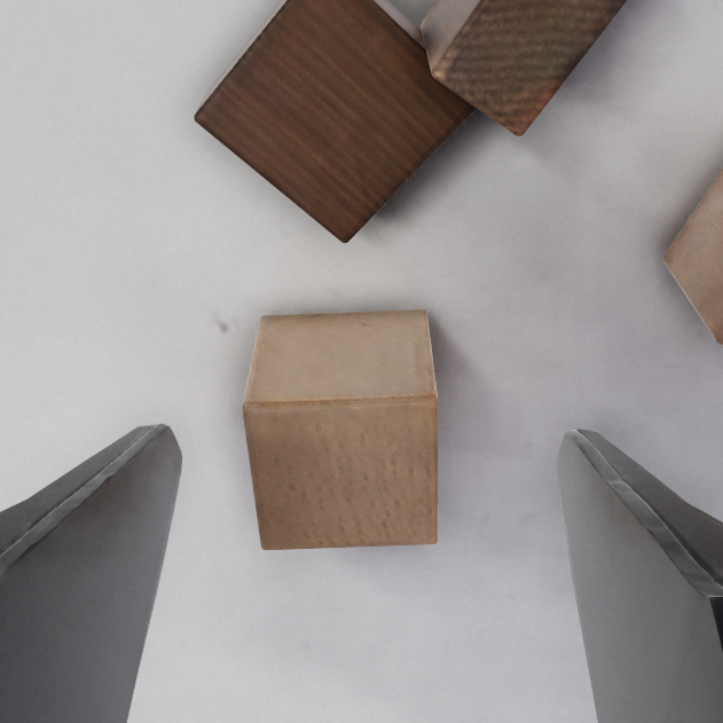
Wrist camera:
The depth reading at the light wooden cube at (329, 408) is 142 mm.
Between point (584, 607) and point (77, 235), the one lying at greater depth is point (77, 235).
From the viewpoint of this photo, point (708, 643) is 86 mm away.
